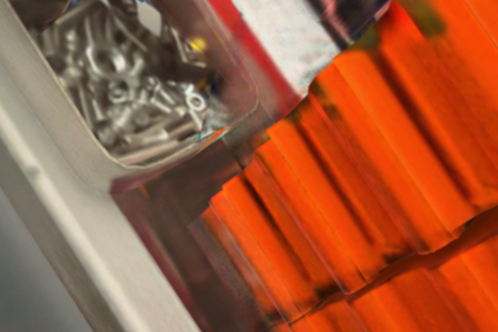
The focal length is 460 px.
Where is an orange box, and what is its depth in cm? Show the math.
Pixel: (327, 127)
Opposite edges: (293, 109), (426, 254)
Span in pixels = √((426 - 293)² + (254 - 109)²) = 197 px
True span ≈ 7.2 cm
Distance from the camera = focal length × true span / span in pixels = 460 × 7.2 / 197 = 16.8 cm
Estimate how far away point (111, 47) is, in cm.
22.9
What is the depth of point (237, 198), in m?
0.21
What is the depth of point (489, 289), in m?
0.14
